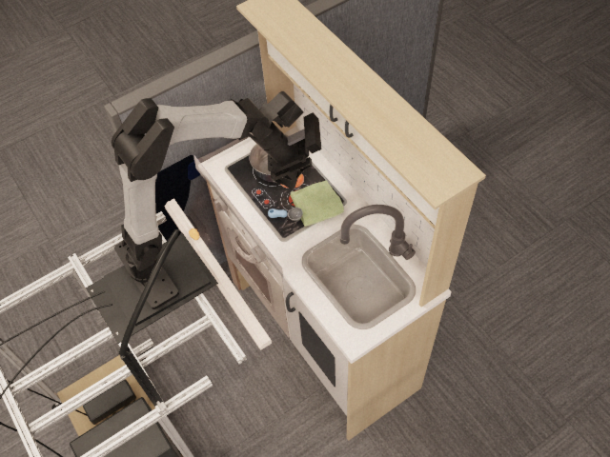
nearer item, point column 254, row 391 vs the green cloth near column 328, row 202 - the green cloth near column 328, row 202
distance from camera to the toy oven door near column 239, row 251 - 1.8 m
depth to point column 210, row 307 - 1.6 m
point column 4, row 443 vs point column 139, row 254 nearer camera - point column 139, row 254
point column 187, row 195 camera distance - 2.0 m
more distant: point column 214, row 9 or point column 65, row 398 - point column 214, row 9
